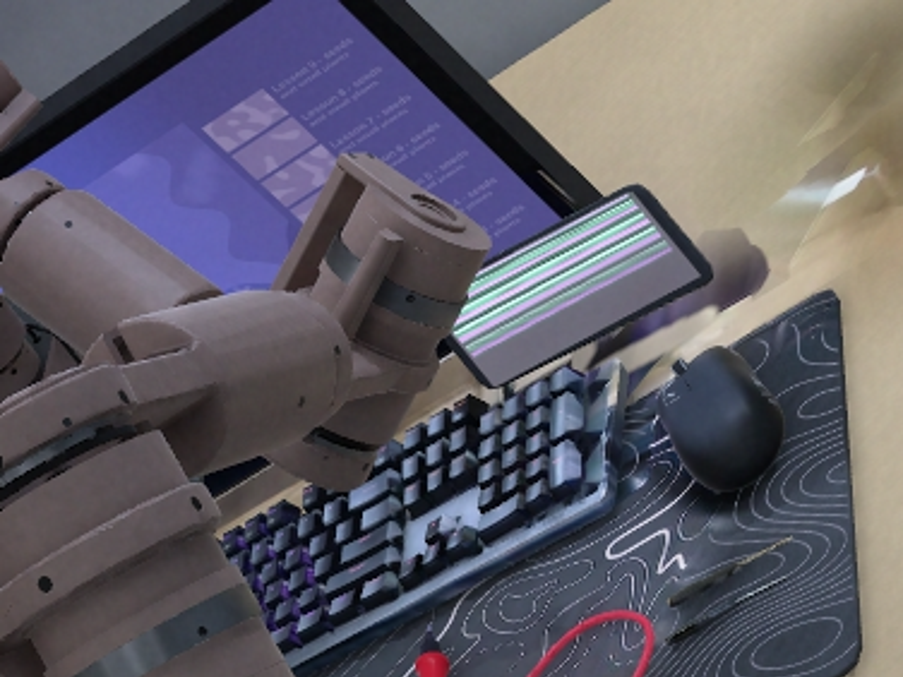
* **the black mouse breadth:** 0.06 m
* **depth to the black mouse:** 2.37 m
